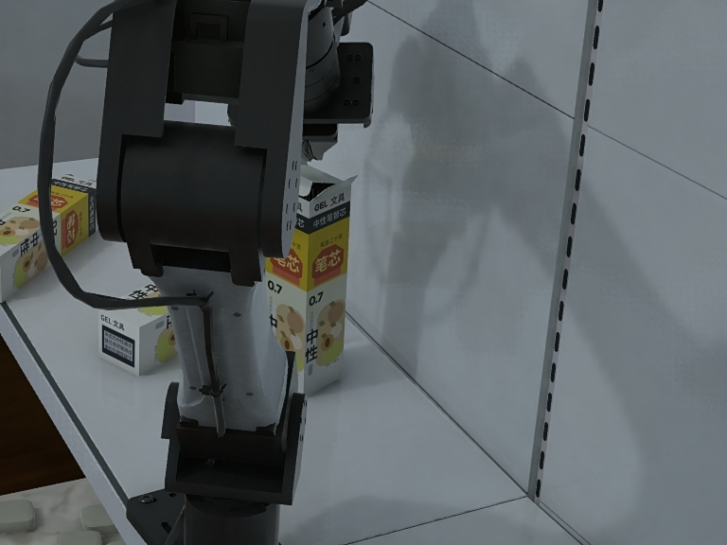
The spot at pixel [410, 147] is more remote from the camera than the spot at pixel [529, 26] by seven inches.
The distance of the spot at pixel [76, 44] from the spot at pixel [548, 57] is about seventeen inches.
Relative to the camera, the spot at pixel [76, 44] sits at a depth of twenty-seven inches.
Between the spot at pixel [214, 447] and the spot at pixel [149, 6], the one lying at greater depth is the spot at pixel [214, 447].
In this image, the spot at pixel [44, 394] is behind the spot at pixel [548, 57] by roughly eight inches.
